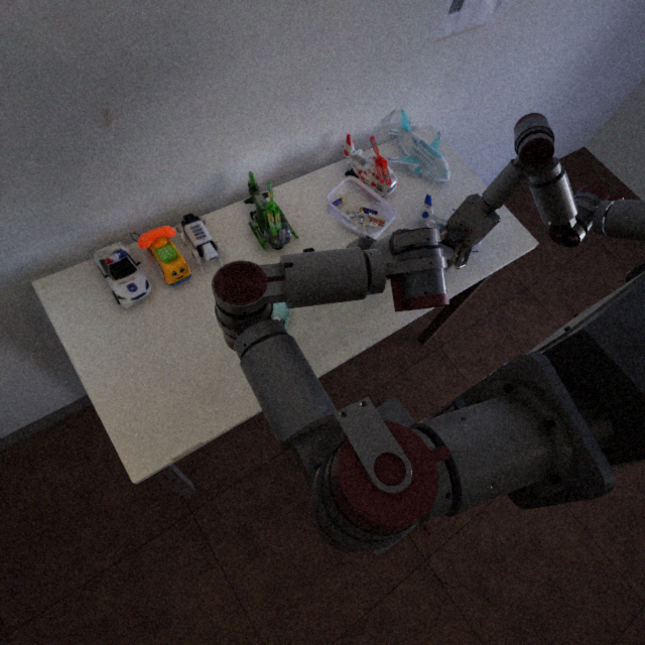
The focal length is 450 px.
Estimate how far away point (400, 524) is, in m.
0.372
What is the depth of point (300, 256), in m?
0.577
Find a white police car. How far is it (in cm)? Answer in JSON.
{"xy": [135, 285], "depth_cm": 98.0}
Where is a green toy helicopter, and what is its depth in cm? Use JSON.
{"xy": [267, 222], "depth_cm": 106.2}
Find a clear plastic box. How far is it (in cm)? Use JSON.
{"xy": [356, 192], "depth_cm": 123.1}
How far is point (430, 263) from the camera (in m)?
0.591
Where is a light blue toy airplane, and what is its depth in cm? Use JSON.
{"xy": [424, 159], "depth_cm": 127.5}
